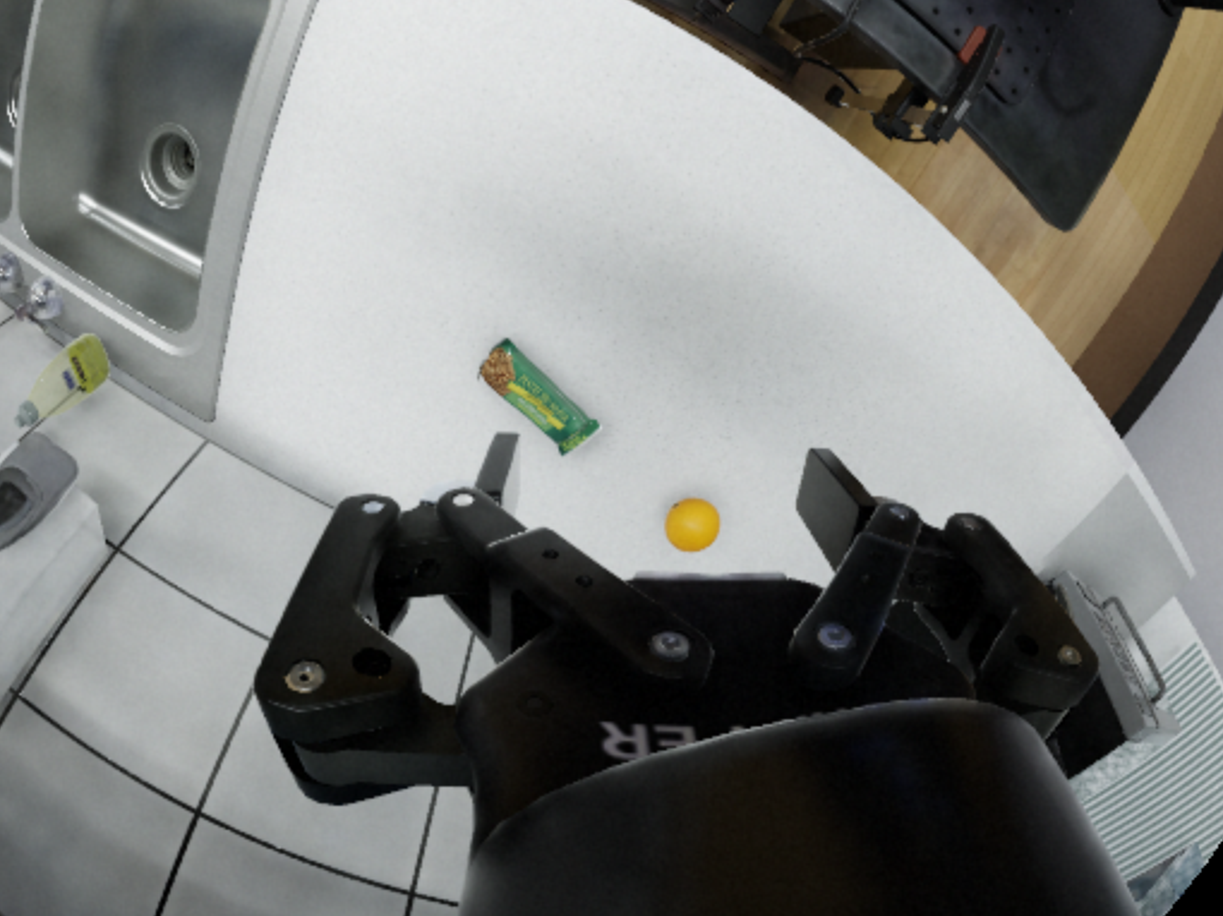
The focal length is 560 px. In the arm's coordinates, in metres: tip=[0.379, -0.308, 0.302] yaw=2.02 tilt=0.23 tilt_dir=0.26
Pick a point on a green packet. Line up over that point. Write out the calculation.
Green packet: at (511, 384)
Going straight down, the gripper lands at: (634, 215)
Offset right in the picture ≈ -0.095 m
Offset up in the picture ≈ -0.155 m
Picture right, in the arm's axes = (cos(yaw), sin(yaw)) = (cos(2.02), sin(2.02)) = (-0.434, 0.901)
Picture up, in the arm's axes = (-sin(yaw), cos(yaw)) = (-0.901, -0.434)
Move = offset right × picture right + offset up × picture up = -0.095 × (-0.434, 0.901) + (-0.155) × (-0.901, -0.434) = (0.181, -0.018) m
New position = tip + move = (0.379, -0.308) + (0.181, -0.018) = (0.560, -0.326) m
Length of the move = √(0.181² + (-0.018)²) = 0.182 m
Lined up before the move (within 0.02 m)? 0.182 ≥ 0.02, so no
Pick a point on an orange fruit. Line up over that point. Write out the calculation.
Orange fruit: at (701, 521)
Going straight down, the gripper lands at: (634, 215)
Offset right in the picture ≈ 0.099 m
Offset up in the picture ≈ -0.285 m
Picture right, in the arm's axes = (cos(yaw), sin(yaw)) = (cos(2.02), sin(2.02)) = (-0.434, 0.901)
Picture up, in the arm's axes = (-sin(yaw), cos(yaw)) = (-0.901, -0.434)
Move = offset right × picture right + offset up × picture up = 0.099 × (-0.434, 0.901) + (-0.285) × (-0.901, -0.434) = (0.214, 0.213) m
New position = tip + move = (0.379, -0.308) + (0.214, 0.213) = (0.593, -0.095) m
Length of the move = √(0.214² + 0.213²) = 0.302 m
Lined up before the move (within 0.02 m)? 0.302 ≥ 0.02, so no
